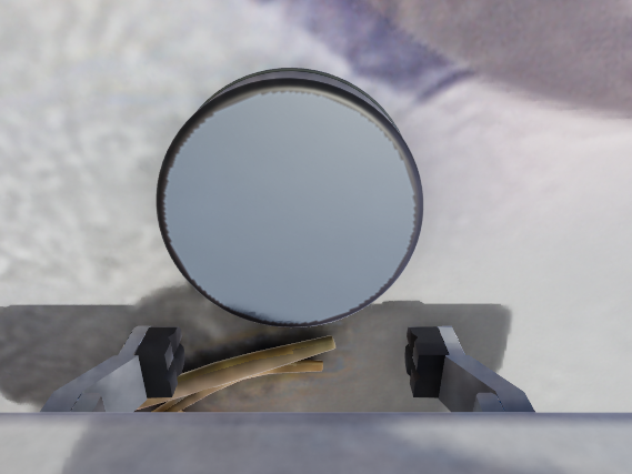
What depth does the camera see point (289,140) at?
A. 5.0 inches
B. 10.1 inches
A
Guess how far the black cylindrical canister at (269,150) is from the lens.
A. 8.8 inches
B. 2.9 inches
C. 5.1 inches
D. 15.3 inches
C
How far off is point (258,265) from whoever took this picture?
A. 19.7 inches
B. 5.7 inches
C. 10.6 inches
B
Let me check the distance from the black cylindrical canister at (269,150) to the wooden splinter at (196,385).
A. 4.3 inches
B. 8.8 inches
A
Which is closer to the camera if you compare point (199,444) and the wooden splinter at (196,385)?
A. point (199,444)
B. the wooden splinter at (196,385)
A
If I'm looking through this camera, how far away is point (477,335)?
A. 2.6 inches
B. 12.4 inches
C. 7.4 inches
D. 4.4 inches
C
